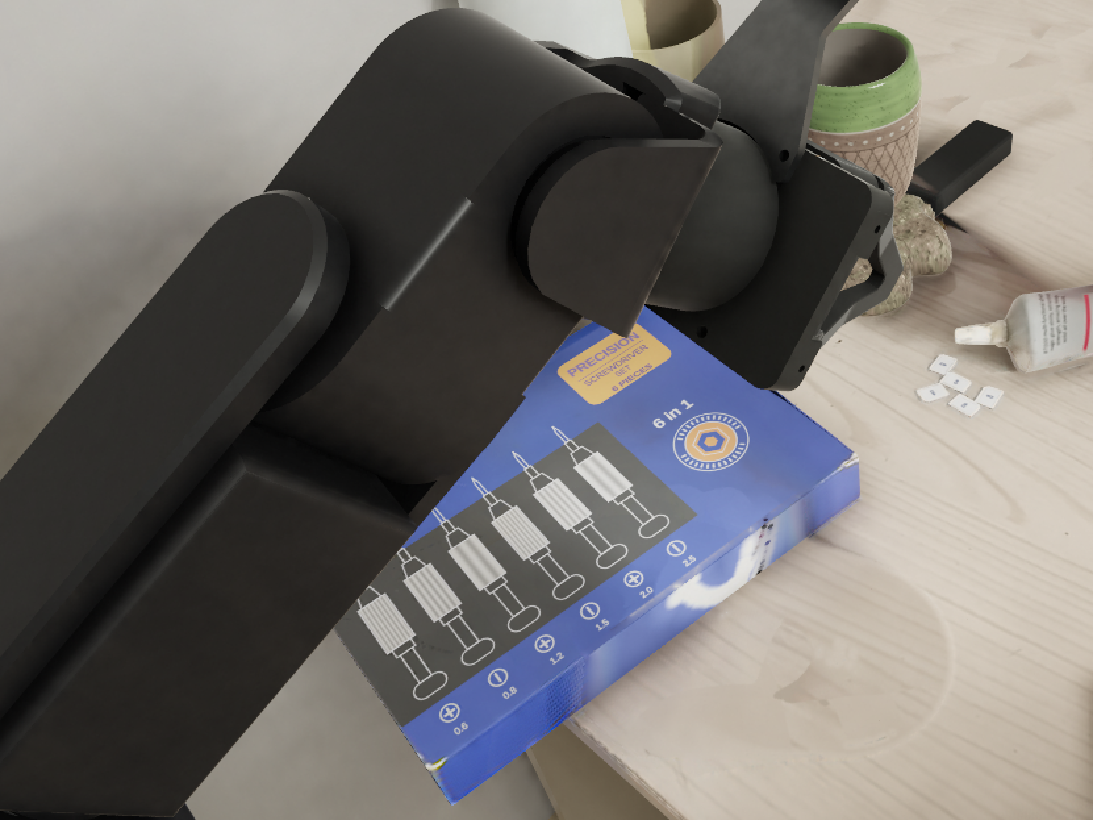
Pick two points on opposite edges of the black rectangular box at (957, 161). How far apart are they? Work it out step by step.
True size ≈ 2.9 cm
Opposite edges: (943, 144), (975, 183)
Size in pixels = √((975 - 943)² + (183 - 144)²) = 50 px
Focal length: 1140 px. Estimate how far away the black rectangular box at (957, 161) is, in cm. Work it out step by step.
Distance = focal length · true size / size in pixels = 1140 · 2.9 / 50 = 66.1 cm
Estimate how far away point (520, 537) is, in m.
0.48
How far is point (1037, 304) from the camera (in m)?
0.51
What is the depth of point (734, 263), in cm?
32.0
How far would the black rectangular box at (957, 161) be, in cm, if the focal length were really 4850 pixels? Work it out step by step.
Distance = focal length · true size / size in pixels = 4850 · 2.9 / 50 = 281.3 cm
